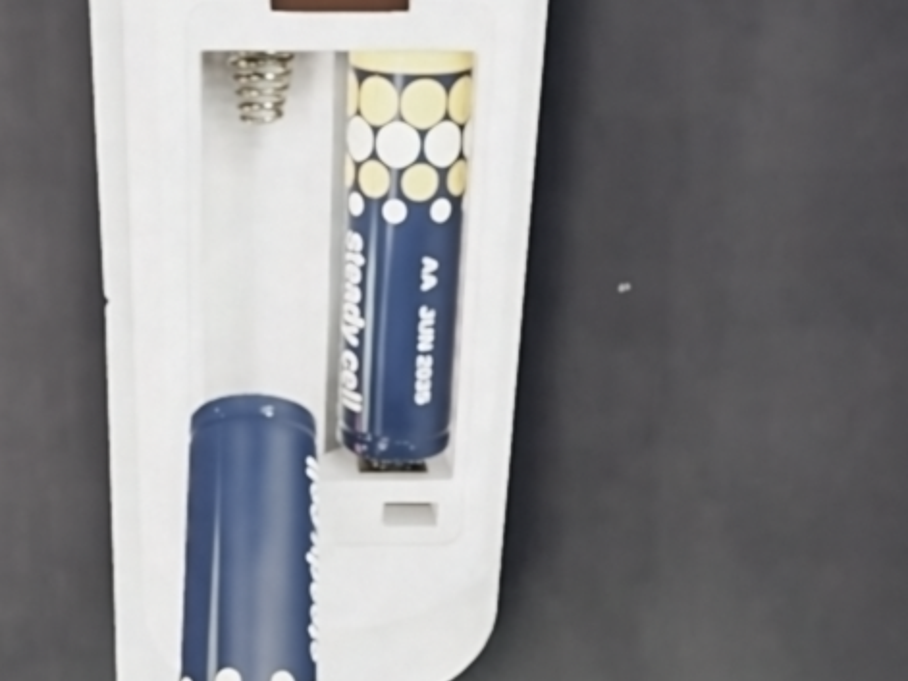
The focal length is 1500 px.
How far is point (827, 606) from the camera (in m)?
0.212
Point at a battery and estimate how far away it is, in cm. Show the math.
Position in the image: (238, 612)
Endpoints: (179, 646), (317, 646)
Span in the image = 317 - 179 = 138 px
Physical span: about 1.4 cm
Depth = focal length * physical span / span in the image = 1500 * 1.4 / 138 = 15.2 cm
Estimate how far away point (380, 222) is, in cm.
17.2
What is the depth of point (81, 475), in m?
0.204
